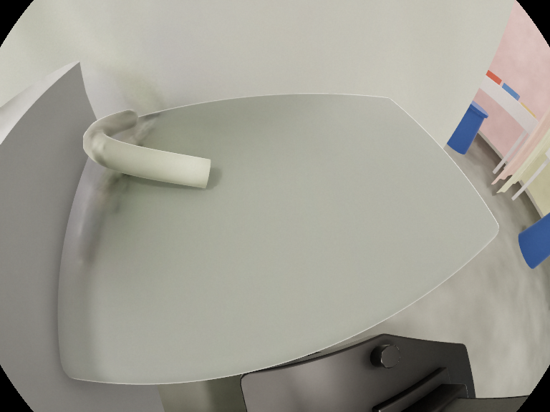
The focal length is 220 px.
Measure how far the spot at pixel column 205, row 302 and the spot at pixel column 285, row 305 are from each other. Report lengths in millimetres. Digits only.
29
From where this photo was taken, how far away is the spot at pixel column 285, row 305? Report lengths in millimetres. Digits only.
73
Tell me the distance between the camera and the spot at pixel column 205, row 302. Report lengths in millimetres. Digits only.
70
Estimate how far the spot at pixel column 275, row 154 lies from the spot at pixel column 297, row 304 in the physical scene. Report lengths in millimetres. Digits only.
78
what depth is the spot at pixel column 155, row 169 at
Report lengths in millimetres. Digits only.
84
